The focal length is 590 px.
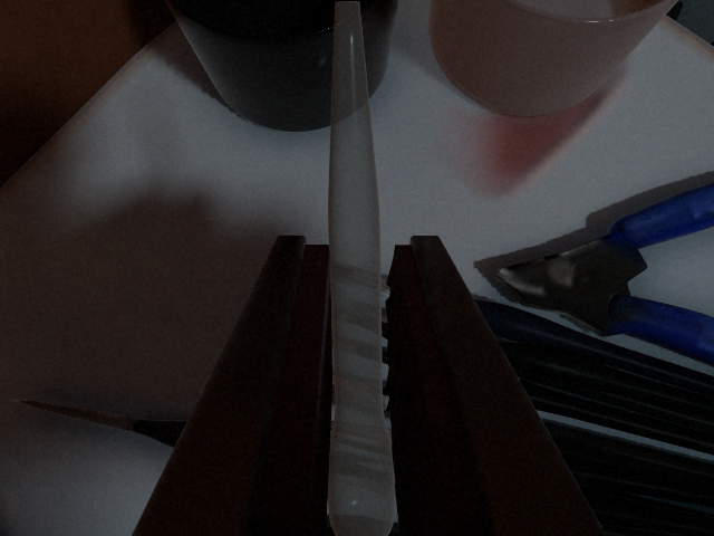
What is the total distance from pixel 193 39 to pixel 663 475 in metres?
0.168

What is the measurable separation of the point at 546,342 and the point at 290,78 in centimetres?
9.9

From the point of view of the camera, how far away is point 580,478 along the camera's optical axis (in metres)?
0.151

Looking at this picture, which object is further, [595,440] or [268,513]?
[595,440]

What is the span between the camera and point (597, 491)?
0.153 m

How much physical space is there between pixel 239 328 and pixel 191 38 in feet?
0.412

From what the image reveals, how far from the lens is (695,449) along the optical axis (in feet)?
0.542

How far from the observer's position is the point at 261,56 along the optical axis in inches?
5.62

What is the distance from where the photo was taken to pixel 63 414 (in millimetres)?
168

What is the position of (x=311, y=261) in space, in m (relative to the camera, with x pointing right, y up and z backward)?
(-0.005, 0.001, -0.065)

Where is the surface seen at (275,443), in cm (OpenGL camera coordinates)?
(-0.5, -1.1, -3.8)

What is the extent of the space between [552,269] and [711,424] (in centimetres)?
6.2

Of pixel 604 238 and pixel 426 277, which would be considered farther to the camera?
pixel 604 238

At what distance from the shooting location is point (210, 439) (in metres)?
0.037

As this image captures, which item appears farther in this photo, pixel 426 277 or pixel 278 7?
pixel 278 7

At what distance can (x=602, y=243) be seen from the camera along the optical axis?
0.171 meters

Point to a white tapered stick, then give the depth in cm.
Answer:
[372,505], 8.1 cm

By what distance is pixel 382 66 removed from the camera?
180mm

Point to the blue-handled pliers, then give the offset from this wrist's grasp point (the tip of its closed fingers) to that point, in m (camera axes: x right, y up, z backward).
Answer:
(602, 274), offset (0.071, 0.005, -0.093)
